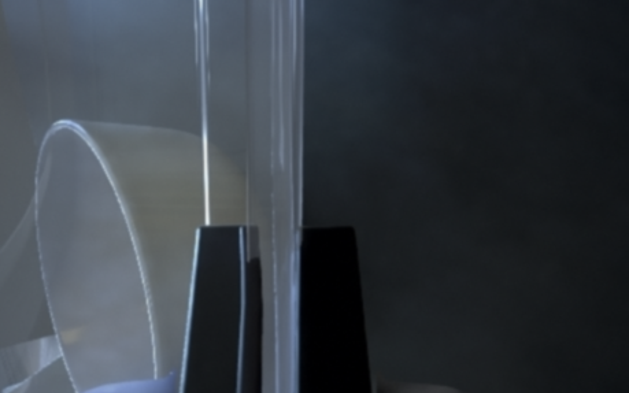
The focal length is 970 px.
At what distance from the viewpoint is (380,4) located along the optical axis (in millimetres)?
350

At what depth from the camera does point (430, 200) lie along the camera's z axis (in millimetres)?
346

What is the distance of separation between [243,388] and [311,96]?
1.055 feet

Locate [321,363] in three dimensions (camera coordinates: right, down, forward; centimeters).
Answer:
(0.1, 1.5, 8.9)

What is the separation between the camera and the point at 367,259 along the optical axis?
0.387 metres

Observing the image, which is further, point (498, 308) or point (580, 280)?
point (498, 308)

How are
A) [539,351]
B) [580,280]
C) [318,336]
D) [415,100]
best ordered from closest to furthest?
[318,336] → [580,280] → [539,351] → [415,100]

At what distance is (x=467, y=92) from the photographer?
0.318 metres

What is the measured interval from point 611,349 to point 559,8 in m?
0.100

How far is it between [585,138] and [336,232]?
0.608 feet

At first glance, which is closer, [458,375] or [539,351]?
[539,351]

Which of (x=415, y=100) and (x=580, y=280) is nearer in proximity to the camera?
(x=580, y=280)

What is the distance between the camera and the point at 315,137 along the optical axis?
40.4 cm

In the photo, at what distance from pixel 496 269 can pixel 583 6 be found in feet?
0.307

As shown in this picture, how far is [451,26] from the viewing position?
0.319 metres

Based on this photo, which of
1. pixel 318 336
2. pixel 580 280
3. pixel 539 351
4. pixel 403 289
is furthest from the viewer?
pixel 403 289

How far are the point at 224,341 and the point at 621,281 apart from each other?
0.209m

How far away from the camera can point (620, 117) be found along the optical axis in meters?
0.267

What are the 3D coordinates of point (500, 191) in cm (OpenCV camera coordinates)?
(6.0, -0.2, 31.3)

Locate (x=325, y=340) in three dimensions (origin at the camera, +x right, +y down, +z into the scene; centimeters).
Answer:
(0.1, 1.4, 9.2)

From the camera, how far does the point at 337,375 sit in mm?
88

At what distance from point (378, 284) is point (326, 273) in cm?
28.3

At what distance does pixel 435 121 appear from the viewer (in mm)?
335
